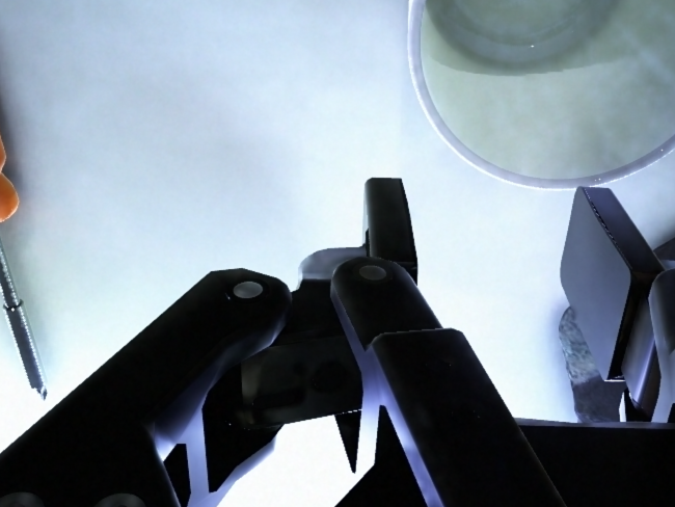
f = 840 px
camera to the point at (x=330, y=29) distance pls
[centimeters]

Approximately 32.7 cm.

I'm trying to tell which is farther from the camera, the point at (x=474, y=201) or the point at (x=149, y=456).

The point at (x=474, y=201).

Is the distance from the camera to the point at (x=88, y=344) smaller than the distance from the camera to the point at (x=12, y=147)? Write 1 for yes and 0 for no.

0

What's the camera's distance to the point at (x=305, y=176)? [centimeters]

Approximately 35.9 cm.

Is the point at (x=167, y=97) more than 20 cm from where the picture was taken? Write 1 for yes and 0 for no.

1

